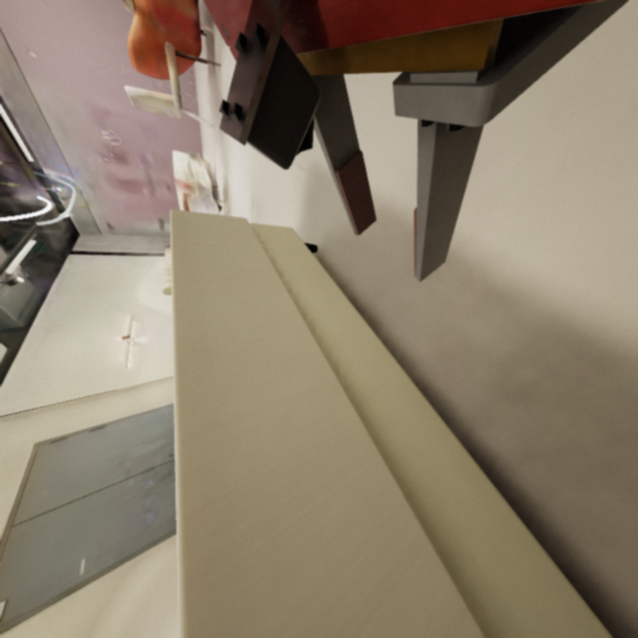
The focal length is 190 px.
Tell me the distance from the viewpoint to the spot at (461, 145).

6.2 centimetres

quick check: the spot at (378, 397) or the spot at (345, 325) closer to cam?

the spot at (378, 397)

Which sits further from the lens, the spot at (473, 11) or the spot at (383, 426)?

the spot at (383, 426)

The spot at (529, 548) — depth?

26.8 centimetres

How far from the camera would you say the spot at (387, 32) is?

3.8 centimetres

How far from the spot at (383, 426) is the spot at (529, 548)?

23.9 centimetres

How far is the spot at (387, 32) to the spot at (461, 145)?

4.1 centimetres

